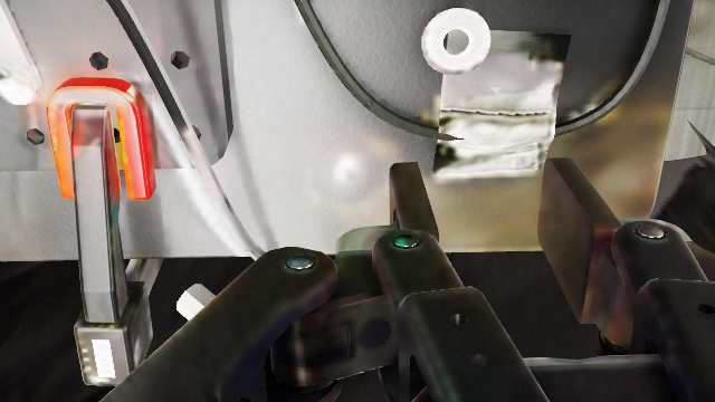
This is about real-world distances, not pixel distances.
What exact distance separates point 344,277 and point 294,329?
0.53 inches

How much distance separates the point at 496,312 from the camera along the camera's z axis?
41.5 cm

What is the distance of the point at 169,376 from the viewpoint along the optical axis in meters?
0.096

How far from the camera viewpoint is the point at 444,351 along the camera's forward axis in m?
0.092

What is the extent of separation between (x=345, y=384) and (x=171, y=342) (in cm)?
28.3

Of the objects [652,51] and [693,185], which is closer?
[652,51]

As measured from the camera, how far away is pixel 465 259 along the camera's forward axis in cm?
46.5

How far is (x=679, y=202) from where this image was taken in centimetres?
49.8

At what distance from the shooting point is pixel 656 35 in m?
0.237

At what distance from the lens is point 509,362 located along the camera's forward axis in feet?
0.295

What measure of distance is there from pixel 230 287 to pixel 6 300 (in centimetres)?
41.7

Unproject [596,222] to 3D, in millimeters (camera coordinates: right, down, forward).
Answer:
(44, 4, 137)

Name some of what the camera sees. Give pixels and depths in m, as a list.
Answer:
- washer (431, 44): 0.240 m

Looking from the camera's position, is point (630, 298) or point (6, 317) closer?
point (630, 298)

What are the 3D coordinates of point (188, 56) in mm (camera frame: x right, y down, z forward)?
(-55, -47, 238)

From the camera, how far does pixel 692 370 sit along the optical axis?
0.088 m

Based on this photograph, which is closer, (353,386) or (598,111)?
(598,111)
